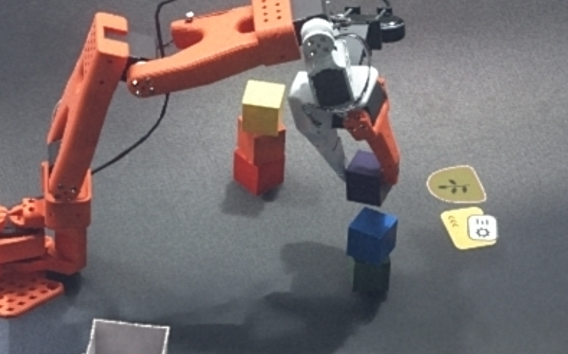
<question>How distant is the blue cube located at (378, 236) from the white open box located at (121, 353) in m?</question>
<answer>0.23 m</answer>
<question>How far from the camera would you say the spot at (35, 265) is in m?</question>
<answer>2.80 m</answer>
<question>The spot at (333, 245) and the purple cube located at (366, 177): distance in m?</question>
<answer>0.11 m</answer>
